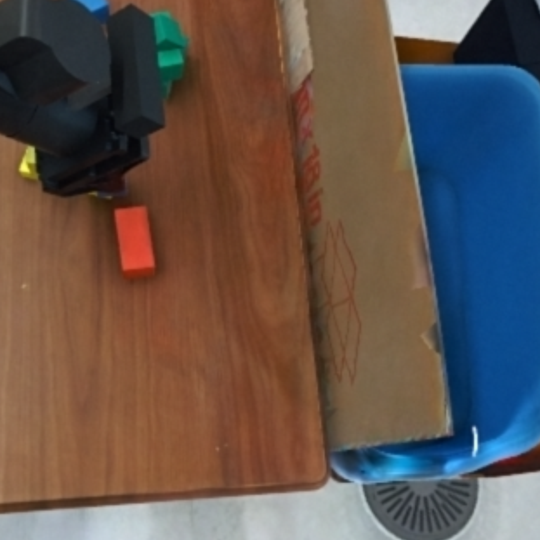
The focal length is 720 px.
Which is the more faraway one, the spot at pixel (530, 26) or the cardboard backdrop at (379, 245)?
the spot at pixel (530, 26)

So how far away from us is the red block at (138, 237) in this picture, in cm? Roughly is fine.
65 centimeters

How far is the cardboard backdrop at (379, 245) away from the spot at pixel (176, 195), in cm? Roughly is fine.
21 centimeters

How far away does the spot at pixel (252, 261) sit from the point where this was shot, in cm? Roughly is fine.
70 centimeters

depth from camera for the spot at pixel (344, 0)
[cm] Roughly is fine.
68 centimeters

